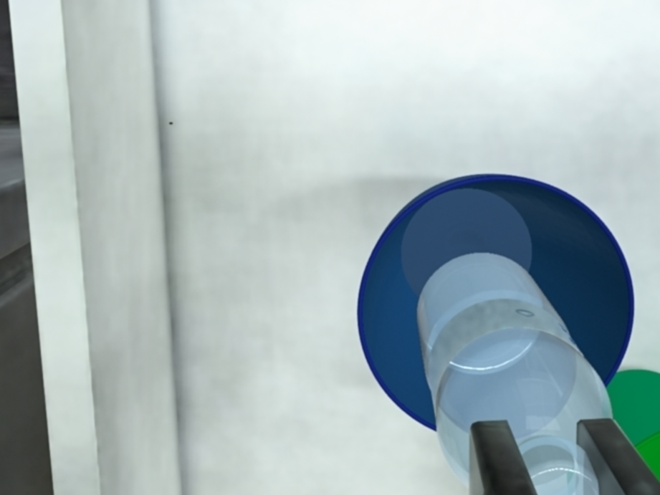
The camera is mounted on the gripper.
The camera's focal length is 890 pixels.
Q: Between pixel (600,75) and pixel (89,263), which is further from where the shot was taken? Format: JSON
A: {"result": "pixel (600,75)"}
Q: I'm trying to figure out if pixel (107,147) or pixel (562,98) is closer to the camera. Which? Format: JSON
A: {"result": "pixel (107,147)"}
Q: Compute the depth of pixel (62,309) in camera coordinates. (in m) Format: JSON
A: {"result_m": 0.239}
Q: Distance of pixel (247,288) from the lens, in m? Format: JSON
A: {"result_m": 0.333}
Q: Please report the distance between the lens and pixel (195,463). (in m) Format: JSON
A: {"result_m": 0.348}
